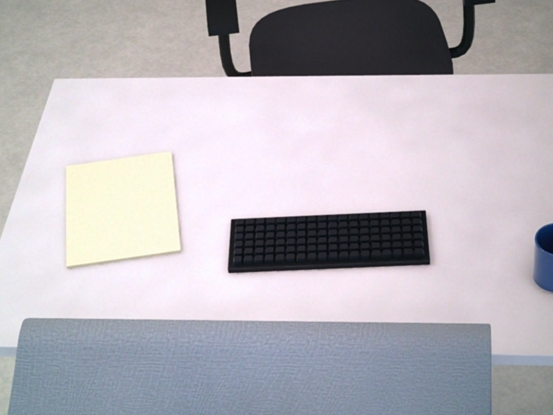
The computer keyboard seen at <263, 242> and the surface at <4, 348>: distance? Use a full sentence.
=> The straight-line distance between the computer keyboard seen at <263, 242> and the surface at <4, 348> is 0.49 metres.
Let me check the distance from the surface at <319, 102> to the surface at <108, 234>. Use a full sentence.
=> A string stretched from the surface at <319, 102> to the surface at <108, 234> would measure 0.54 metres.
Let me know the depth of the computer keyboard seen at <263, 242>. Use a full sentence.
=> The image puts the computer keyboard seen at <263, 242> at a depth of 2.41 metres.
distance camera the surface at <279, 169>
Use a full sentence.
=> From the lens, the surface at <279, 169> is about 2.58 metres away.
In terms of depth, which comes first from the camera: the surface at <254, 367> or the surface at <319, 102>? Use a full sentence.
=> Between the surface at <319, 102> and the surface at <254, 367>, the nearer to the camera turns out to be the surface at <254, 367>.
Tell me the distance between the camera and the surface at <4, 348>. Use a full sentence.
=> From the viewpoint of this photo, the surface at <4, 348> is 2.30 metres away.
